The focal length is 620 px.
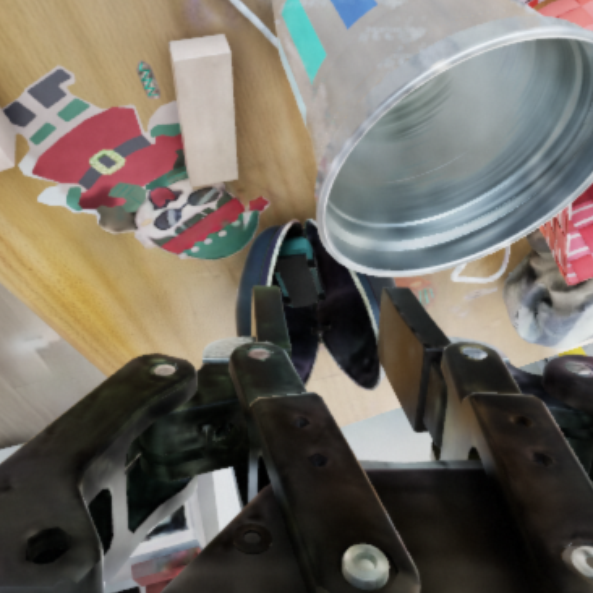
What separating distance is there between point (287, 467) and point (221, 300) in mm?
344

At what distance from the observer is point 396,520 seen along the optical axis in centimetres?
8.6

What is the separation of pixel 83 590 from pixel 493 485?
0.06m

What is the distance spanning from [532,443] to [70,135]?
0.824 feet

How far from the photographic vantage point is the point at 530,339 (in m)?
0.50

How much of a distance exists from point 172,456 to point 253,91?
212mm

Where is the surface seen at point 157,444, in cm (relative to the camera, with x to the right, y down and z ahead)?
(-2.6, 2.7, 11.5)

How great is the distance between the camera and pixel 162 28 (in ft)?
0.81

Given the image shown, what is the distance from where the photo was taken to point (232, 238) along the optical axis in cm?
37.3

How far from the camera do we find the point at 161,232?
35.0 centimetres

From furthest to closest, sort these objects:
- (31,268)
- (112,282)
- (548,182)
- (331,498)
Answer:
(112,282) > (31,268) > (548,182) > (331,498)

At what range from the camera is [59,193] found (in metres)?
0.30

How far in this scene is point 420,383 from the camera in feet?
0.45

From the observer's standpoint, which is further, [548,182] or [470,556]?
[548,182]

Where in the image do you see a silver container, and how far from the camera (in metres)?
[386,65], 0.164 metres

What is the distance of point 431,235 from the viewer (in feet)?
0.76

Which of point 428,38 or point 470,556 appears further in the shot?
point 428,38

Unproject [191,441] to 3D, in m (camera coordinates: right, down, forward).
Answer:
(-0.020, 0.027, 0.117)
